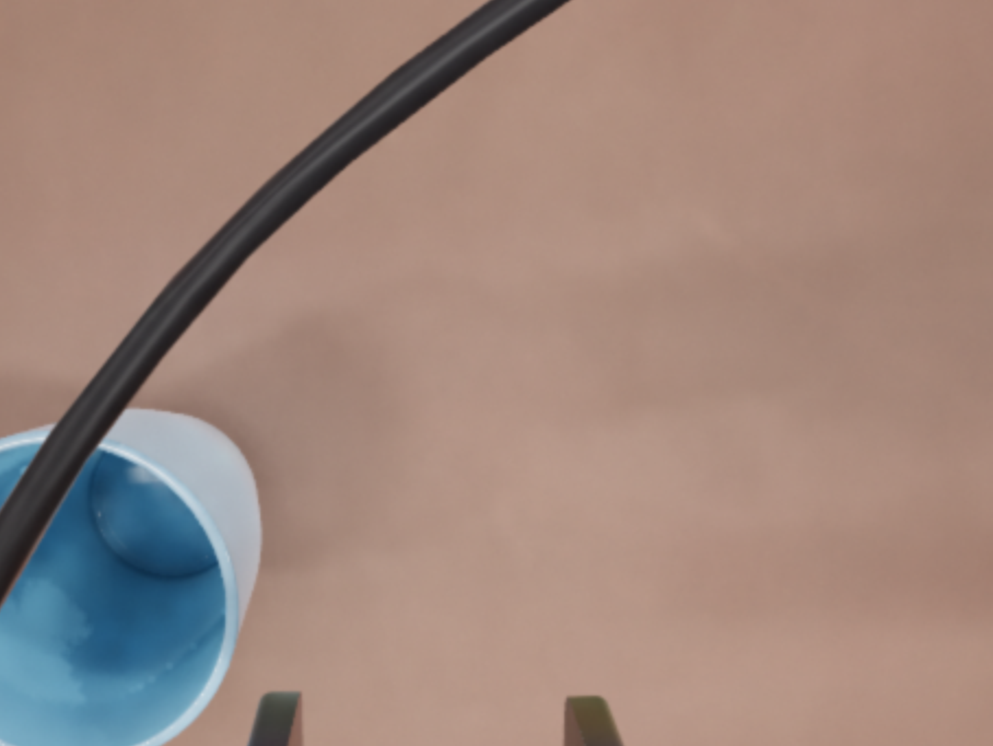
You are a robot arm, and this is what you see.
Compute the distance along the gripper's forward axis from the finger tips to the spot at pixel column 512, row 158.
17cm
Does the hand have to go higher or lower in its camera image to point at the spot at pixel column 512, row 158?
up
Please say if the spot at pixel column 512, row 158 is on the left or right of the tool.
right
